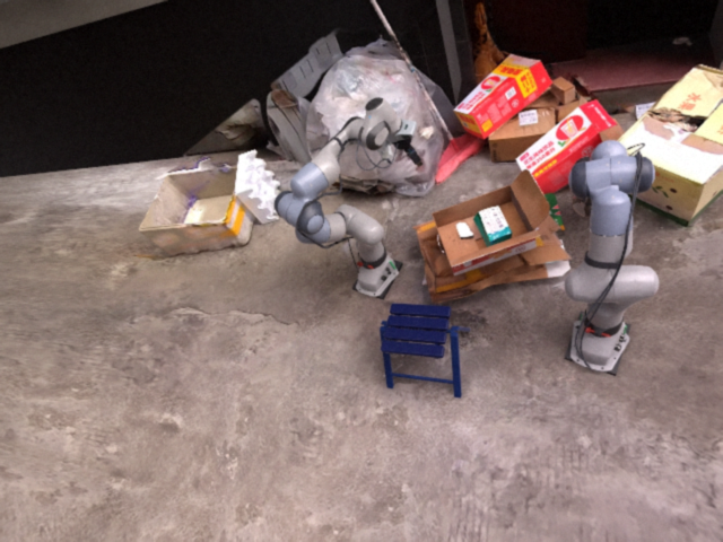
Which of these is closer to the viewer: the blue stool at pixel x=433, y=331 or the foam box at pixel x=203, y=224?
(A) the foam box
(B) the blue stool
B
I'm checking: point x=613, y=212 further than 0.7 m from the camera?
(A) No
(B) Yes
B
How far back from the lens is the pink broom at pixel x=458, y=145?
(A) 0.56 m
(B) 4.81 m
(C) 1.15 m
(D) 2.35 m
D
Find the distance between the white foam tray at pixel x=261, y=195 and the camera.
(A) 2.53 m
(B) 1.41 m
A
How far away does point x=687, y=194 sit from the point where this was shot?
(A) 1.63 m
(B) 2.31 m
A
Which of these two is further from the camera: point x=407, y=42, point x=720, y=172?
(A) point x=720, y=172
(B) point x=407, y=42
B
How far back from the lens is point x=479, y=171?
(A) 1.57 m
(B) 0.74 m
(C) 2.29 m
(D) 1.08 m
C
